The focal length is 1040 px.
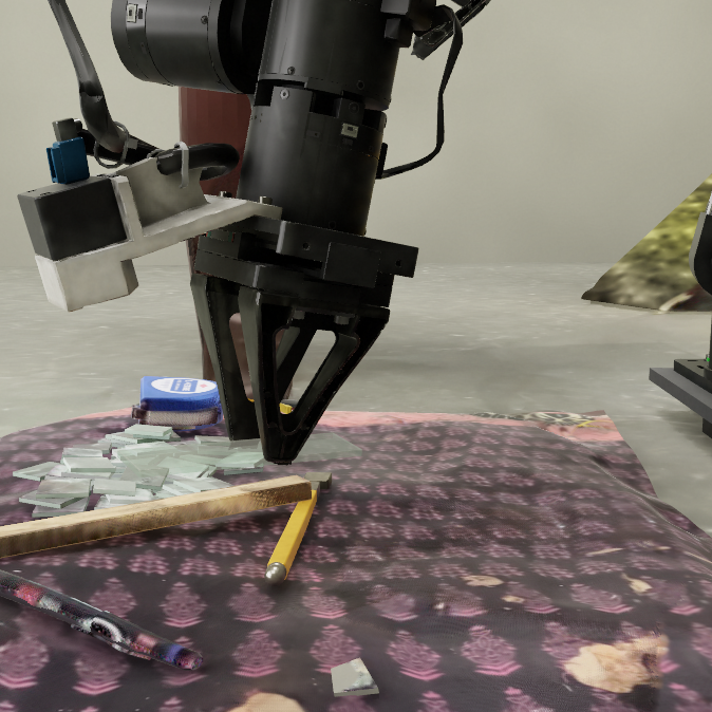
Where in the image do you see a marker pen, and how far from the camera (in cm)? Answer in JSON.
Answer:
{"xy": [112, 623], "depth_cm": 44.5}

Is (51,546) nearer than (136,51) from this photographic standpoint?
No

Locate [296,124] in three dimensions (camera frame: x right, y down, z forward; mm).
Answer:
(-24, -94, 418)

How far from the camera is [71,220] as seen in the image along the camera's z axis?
38.6 centimetres

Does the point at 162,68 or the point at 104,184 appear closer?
the point at 104,184

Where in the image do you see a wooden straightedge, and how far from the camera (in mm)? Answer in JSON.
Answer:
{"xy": [219, 506], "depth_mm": 585}

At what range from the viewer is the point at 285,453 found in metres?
0.448

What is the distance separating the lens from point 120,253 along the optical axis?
1.295ft

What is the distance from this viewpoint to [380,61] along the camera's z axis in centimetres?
42.5

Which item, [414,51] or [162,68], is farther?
[414,51]

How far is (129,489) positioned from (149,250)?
26.2 centimetres

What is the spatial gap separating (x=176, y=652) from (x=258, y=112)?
22.3cm

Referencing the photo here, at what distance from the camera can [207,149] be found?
0.417 meters

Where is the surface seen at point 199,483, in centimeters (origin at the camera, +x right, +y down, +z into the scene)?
(-9.7, 7.9, 65.0)

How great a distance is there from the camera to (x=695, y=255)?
34.27 inches

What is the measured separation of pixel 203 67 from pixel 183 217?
8.0cm

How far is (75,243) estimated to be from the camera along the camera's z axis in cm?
38.9

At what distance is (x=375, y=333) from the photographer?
1.447 ft
